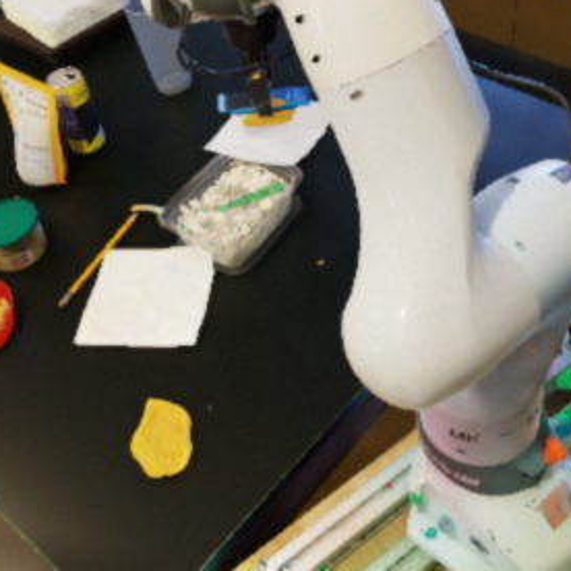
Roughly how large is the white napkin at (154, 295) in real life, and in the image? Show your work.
Actual span ~ 16.6 cm
Endpoints: (91, 295), (208, 295)
Apparent span = 208 - 91 = 117 px
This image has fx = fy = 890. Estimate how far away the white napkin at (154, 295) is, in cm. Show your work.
Depth = focal length * actual span / apparent span = 890 * 16.6 / 117 = 126.3 cm
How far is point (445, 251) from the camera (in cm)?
61.6
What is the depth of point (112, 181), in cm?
138.9
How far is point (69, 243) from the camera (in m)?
1.298
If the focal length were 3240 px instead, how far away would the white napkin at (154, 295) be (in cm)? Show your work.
Depth = focal length * actual span / apparent span = 3240 * 16.6 / 117 = 459.7 cm
